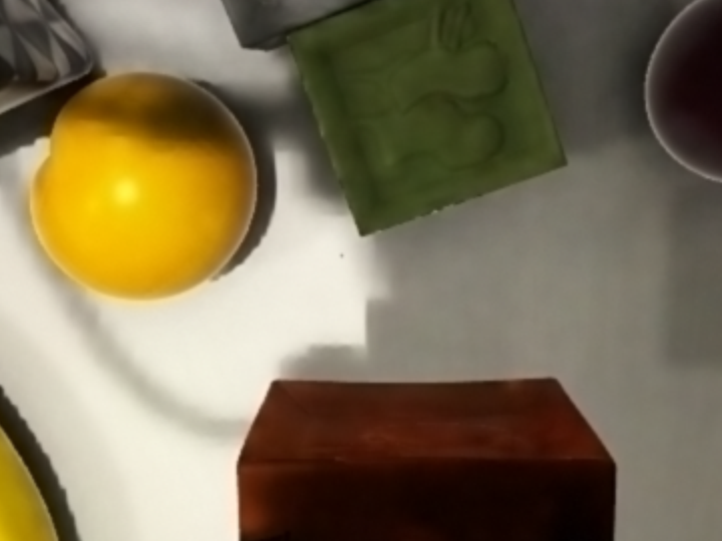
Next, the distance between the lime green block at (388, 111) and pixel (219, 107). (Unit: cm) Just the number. 5.0
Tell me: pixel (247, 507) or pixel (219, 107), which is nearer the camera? pixel (247, 507)
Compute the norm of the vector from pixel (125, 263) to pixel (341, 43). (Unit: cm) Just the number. 7.7
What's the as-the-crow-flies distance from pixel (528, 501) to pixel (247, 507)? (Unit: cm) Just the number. 4.1
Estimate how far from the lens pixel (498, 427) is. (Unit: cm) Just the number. 18.8
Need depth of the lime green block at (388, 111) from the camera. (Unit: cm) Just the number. 25.8
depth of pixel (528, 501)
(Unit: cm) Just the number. 15.8
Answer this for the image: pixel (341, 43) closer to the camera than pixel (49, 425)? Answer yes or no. yes
